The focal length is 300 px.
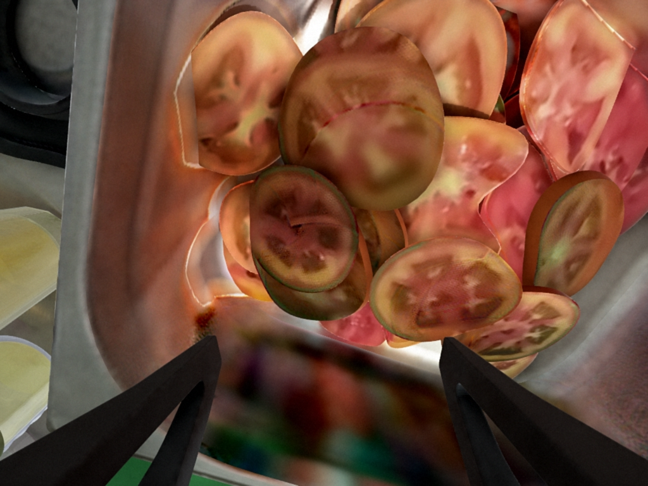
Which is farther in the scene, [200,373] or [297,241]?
[297,241]

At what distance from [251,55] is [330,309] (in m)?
0.130

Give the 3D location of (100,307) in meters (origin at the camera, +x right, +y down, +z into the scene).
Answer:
(-0.086, 0.025, 0.116)

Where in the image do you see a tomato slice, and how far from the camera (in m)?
[585,206], 0.150 m

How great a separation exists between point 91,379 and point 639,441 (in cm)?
29.0

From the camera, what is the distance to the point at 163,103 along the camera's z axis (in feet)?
0.348

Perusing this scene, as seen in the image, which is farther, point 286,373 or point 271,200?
point 286,373

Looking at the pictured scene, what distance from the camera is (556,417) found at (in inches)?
2.42

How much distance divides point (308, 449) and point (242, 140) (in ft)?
0.537

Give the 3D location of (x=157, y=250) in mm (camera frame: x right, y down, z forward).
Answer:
(-77, 4, 139)

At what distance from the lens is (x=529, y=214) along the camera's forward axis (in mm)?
154

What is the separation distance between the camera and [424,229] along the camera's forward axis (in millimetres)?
152

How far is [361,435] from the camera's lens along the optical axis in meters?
0.172

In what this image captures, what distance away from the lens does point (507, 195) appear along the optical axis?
148mm

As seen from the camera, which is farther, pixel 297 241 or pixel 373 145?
pixel 297 241

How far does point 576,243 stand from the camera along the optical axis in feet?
0.523

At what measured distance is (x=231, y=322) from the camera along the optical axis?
19.4cm

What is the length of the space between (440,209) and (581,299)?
14.6 centimetres
